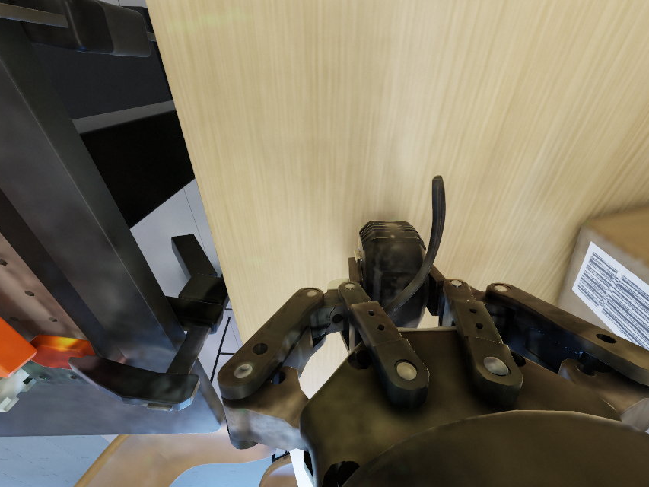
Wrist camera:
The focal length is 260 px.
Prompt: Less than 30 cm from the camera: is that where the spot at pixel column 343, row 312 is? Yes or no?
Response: yes

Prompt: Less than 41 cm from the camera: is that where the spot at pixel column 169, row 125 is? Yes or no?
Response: yes

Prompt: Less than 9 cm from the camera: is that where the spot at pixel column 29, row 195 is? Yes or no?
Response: no

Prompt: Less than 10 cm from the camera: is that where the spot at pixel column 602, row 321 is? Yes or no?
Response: no

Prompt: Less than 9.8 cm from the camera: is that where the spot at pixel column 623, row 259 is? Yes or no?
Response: no

